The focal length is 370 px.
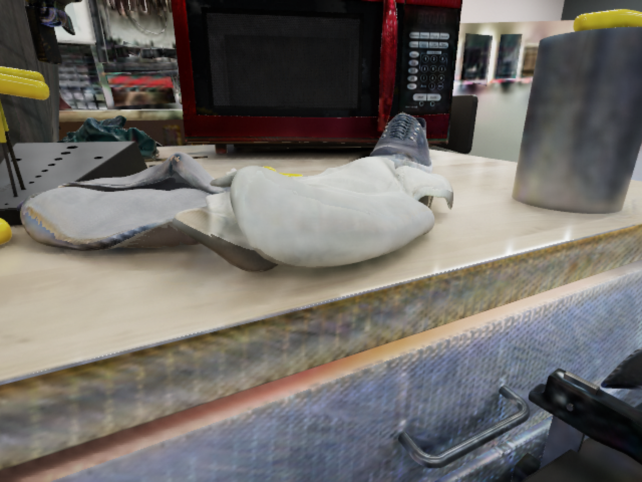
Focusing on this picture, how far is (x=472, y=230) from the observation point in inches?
11.54

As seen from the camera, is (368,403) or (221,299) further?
(368,403)

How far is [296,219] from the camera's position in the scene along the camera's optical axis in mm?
191

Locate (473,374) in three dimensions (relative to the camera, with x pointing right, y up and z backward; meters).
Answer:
(0.115, -0.100, -0.274)

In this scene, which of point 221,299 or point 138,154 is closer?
point 221,299

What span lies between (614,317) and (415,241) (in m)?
0.24

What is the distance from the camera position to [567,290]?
12.14 inches

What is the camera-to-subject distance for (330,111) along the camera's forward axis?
0.66 metres

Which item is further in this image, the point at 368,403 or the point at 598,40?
the point at 598,40

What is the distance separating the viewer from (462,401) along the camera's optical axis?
279 millimetres

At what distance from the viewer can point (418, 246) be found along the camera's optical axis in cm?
26.0

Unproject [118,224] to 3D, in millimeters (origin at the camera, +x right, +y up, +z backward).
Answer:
(-136, 11, -251)

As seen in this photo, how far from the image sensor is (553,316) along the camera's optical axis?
0.984 ft

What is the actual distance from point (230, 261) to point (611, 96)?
0.34m

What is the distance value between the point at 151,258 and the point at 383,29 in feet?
1.75

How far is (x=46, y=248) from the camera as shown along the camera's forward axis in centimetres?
25.8

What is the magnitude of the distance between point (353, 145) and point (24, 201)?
0.56 m
